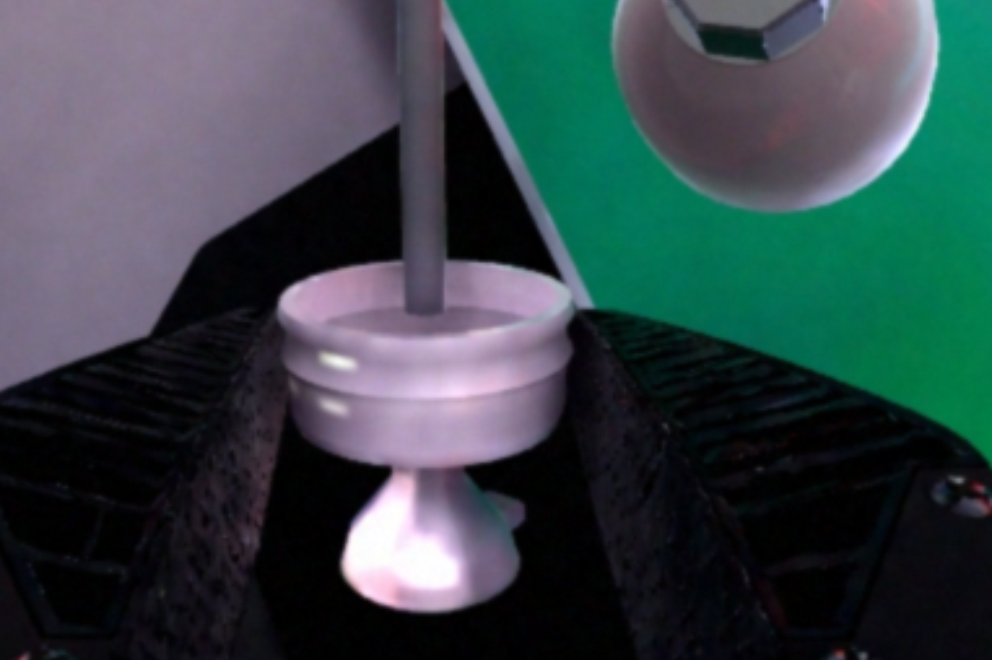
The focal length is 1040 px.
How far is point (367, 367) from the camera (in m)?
0.112
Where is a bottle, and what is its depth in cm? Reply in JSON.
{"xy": [725, 6], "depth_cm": 26.1}
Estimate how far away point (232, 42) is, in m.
1.229
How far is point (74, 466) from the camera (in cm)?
8.7
